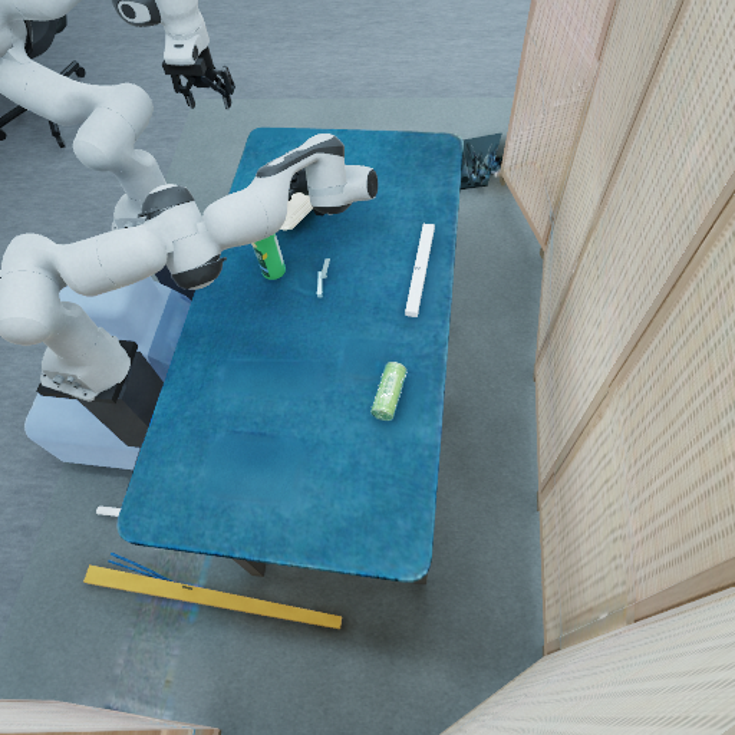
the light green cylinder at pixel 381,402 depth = 1.36 meters.
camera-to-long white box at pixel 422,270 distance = 1.59 meters.
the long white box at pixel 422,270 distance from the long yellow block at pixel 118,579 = 1.38 meters.
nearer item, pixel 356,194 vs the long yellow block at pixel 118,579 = Pixel 356,194.
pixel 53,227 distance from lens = 2.78 meters.
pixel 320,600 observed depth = 1.87 meters.
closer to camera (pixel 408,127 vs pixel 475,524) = Pixel 475,524.
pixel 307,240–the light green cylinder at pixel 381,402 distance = 0.59 meters.
